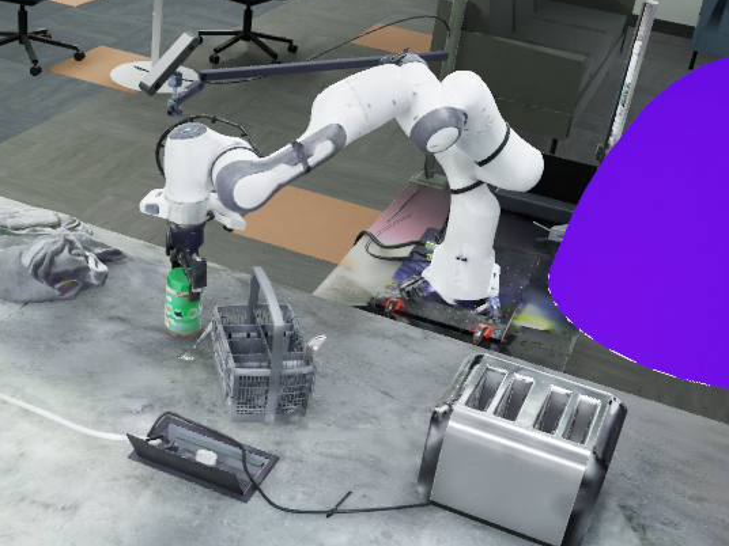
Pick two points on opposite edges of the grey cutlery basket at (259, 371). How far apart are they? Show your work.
Actual size ≈ 18.8 cm
Edge pixels: (213, 360), (303, 335)
Apparent size = sqrt((303 - 213)^2 + (360 - 335)^2) = 93 px
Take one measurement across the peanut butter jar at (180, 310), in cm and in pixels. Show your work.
Actual size ≈ 7.3 cm
Edge pixels: (164, 309), (201, 312)
Apparent size = sqrt((201 - 164)^2 + (312 - 309)^2) = 37 px
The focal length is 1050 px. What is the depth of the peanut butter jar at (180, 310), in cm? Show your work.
Distance from the camera = focal length * actual size / apparent size = 1050 * 7.3 / 37 = 207.2 cm
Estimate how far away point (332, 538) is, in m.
1.677
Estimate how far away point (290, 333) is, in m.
2.013
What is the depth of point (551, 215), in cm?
287.8
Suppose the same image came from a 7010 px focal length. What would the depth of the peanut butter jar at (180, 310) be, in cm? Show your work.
Distance from the camera = focal length * actual size / apparent size = 7010 * 7.3 / 37 = 1383.1 cm
